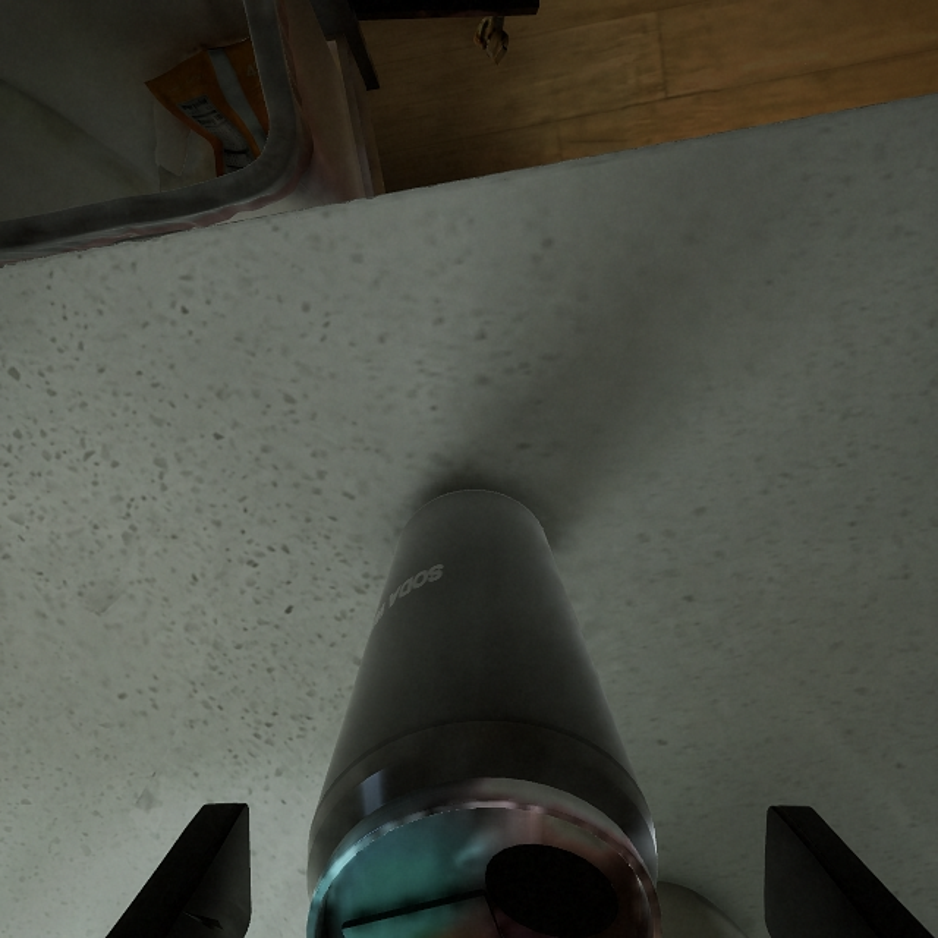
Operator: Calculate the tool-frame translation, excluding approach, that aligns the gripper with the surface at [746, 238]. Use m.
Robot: right by 0.091 metres, up by 0.140 metres
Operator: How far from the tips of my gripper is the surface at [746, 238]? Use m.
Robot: around 0.200 metres
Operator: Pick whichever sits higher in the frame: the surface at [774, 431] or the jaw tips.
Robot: the surface at [774, 431]
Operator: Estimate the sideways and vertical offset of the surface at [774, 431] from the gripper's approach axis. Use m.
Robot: right by 0.109 metres, up by 0.072 metres
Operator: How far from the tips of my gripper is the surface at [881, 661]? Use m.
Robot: around 0.215 metres
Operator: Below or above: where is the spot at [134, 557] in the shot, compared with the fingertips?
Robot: above
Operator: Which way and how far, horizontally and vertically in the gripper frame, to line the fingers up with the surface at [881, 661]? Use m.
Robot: right by 0.164 metres, down by 0.023 metres
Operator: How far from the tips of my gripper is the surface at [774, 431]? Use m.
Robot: around 0.178 metres
